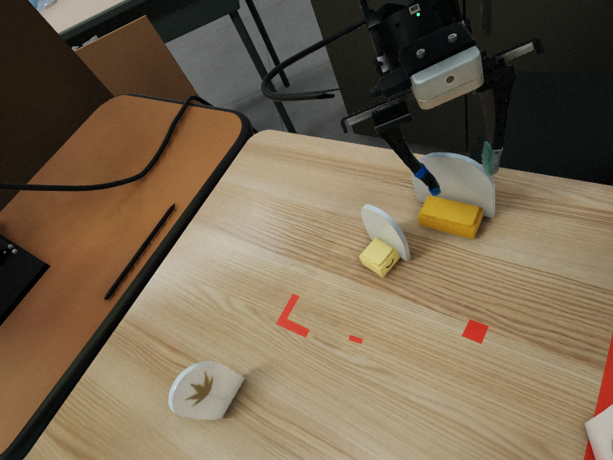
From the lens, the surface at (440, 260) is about 45.3 cm away.
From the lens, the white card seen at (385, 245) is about 45.9 cm away.
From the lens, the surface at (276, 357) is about 45.7 cm away.
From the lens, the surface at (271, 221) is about 56.7 cm away.
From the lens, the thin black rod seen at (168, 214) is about 62.7 cm away.
